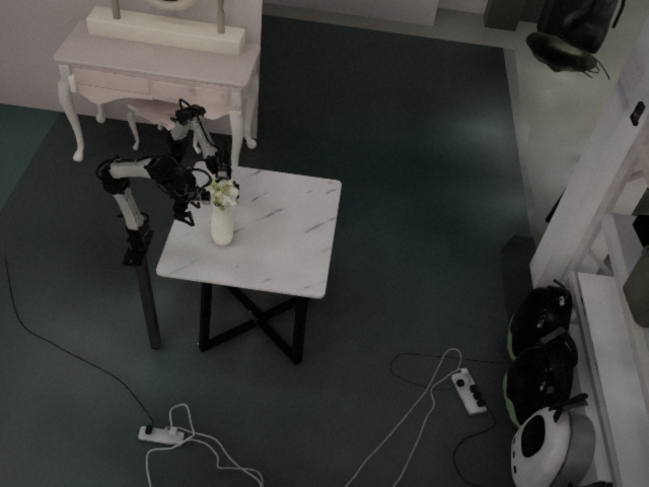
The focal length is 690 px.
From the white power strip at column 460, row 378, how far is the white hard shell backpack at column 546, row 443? The distance is about 0.63 m.
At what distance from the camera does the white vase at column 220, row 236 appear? The depth is 2.95 m.
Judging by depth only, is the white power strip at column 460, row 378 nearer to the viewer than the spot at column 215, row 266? No
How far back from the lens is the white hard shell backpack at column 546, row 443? Roughly 2.96 m.
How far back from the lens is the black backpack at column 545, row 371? 3.14 m or so.
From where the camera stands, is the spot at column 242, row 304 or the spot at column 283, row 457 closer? Pretty sure it's the spot at column 283, row 457.
